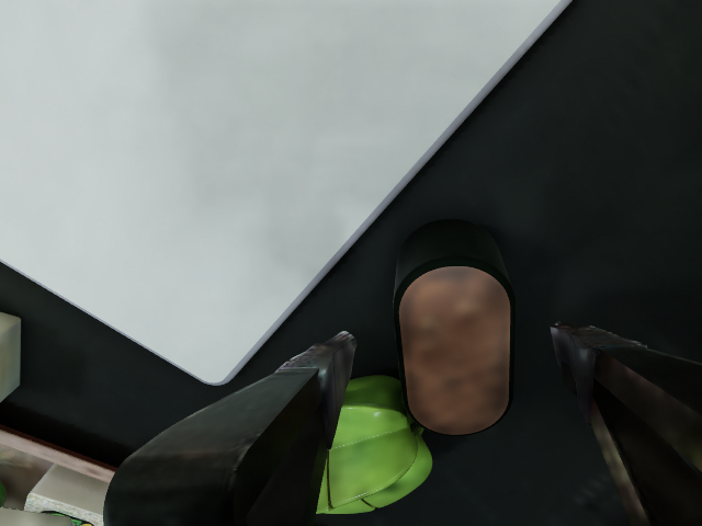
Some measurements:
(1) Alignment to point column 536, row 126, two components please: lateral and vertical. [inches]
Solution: Lining the jaws up with point column 536, row 126 requires a translation of 1.1 inches right and 2.3 inches up.
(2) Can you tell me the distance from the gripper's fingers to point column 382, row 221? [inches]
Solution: The straight-line distance between the gripper tips and point column 382, row 221 is 1.8 inches.
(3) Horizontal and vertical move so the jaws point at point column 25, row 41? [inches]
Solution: The planar move that aligns the end effector with point column 25, row 41 is 4.8 inches left and 3.3 inches up.
